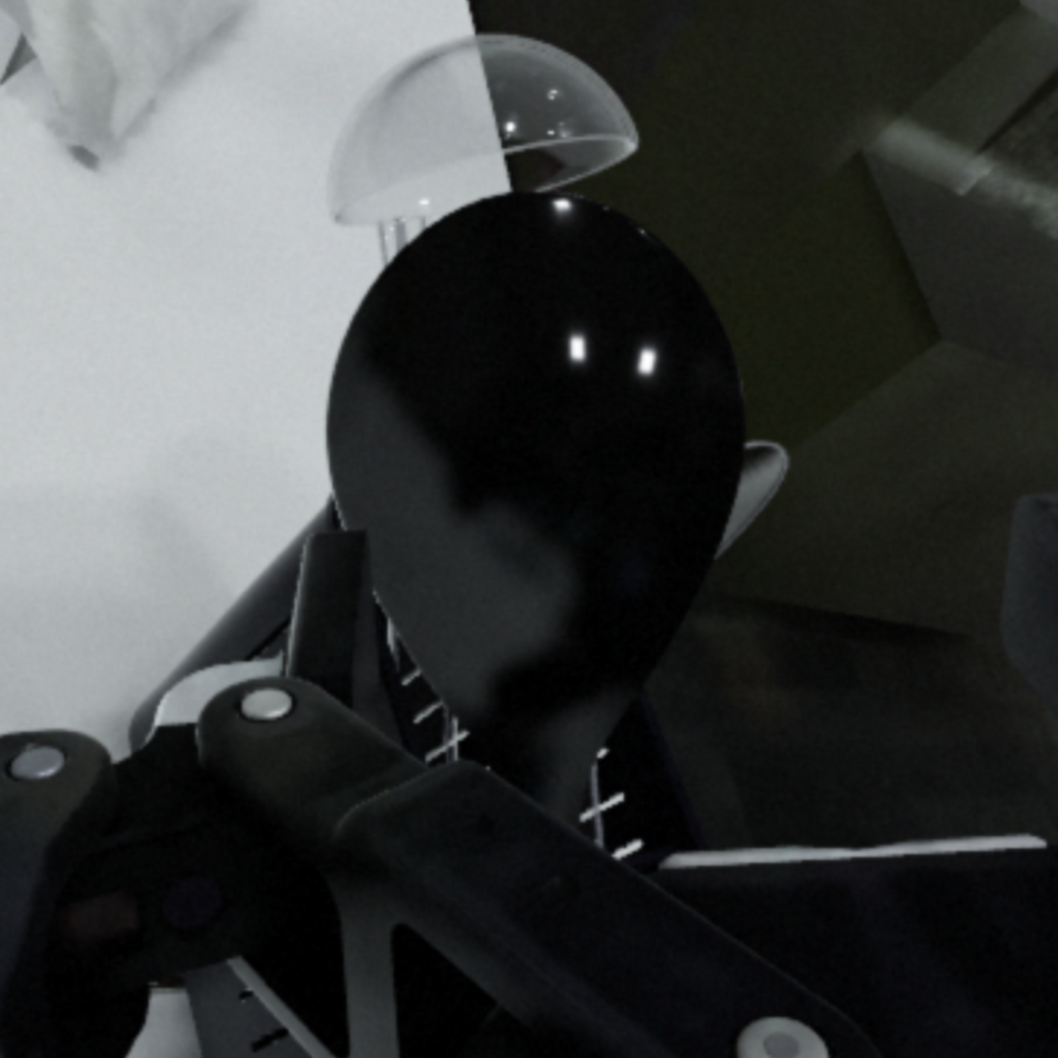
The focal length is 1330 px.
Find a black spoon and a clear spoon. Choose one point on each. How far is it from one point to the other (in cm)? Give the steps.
Black spoon: at (523, 362), depth ~ 17.0 cm
Clear spoon: at (450, 158), depth ~ 20.3 cm
Difference across the image ~ 3.5 cm
Depth difference = 20.3 - 17.0 = 3.3 cm
Distance = sqrt(difference across the image**2 + depth difference**2) = sqrt(3.5**2 + 3.3**2) = 4.8 cm
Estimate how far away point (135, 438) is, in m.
0.374
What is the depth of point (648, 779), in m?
0.268
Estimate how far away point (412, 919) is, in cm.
9.1
